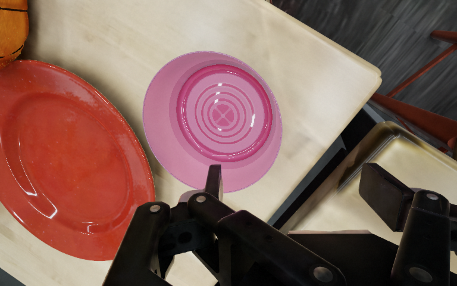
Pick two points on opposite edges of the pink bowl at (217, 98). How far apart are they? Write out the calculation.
Physical span ≈ 12.2 cm
Edge pixels: (160, 69), (264, 174)
Apparent span = √((264 - 160)² + (174 - 69)²) = 148 px
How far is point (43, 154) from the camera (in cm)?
32.9
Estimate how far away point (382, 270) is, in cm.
7.4
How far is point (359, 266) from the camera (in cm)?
7.6
